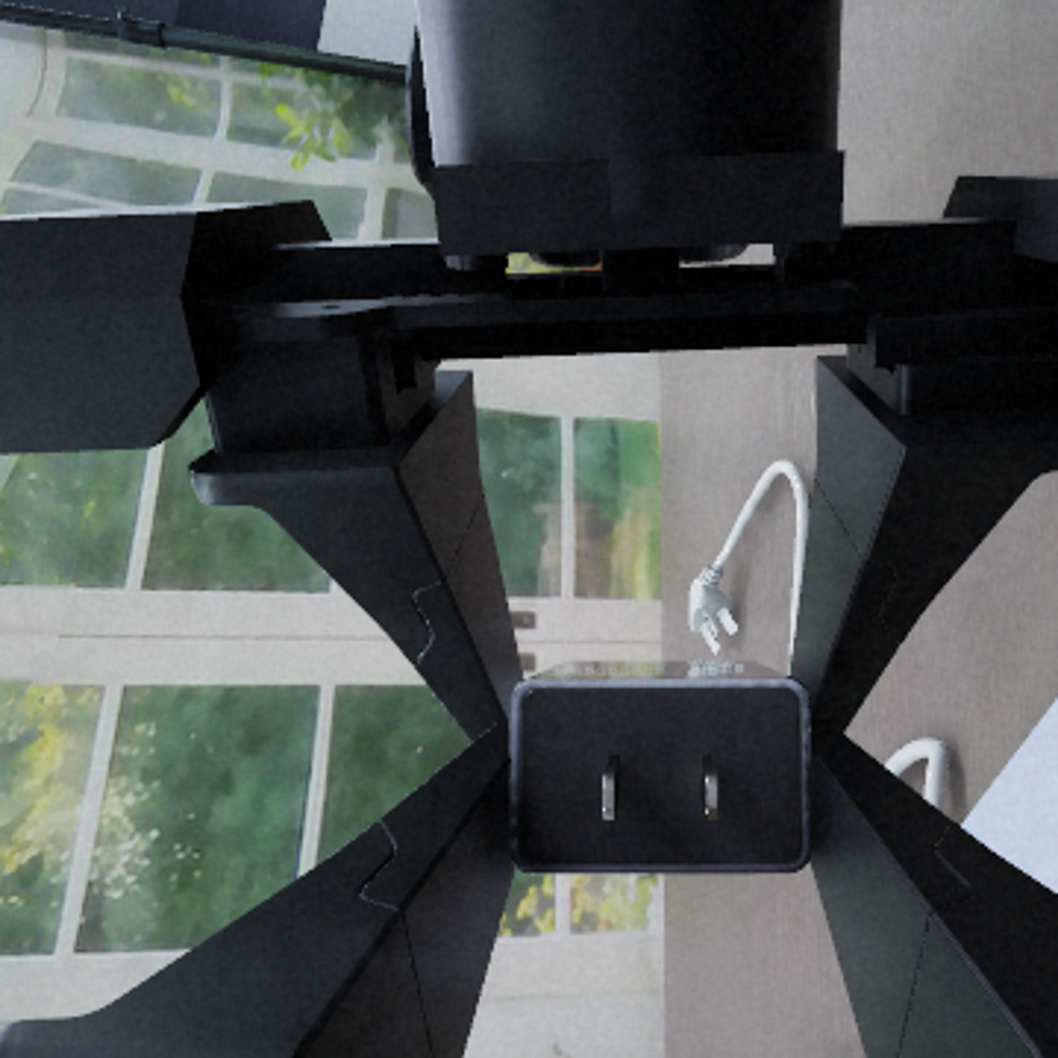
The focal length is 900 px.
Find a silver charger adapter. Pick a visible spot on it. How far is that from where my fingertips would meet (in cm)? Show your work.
Where the fingertips would meet: pixel (675, 735), depth ≈ 14.4 cm
Silver charger adapter: pixel (745, 768), depth ≈ 12.6 cm
Ahead = object depth − fingertip depth = 12.6 − 14.4 = -1.8 cm
Right of the fingertips ≈ 0.9 cm
Down from the fingertips ≈ 0.0 cm
Straight-line distance = √(ahead² + right² + down²) = √((-1.8)² + 0.9² + 0.0²) = 2.0 cm
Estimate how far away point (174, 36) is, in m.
0.94
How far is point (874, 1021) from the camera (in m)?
0.11
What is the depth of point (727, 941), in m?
0.56
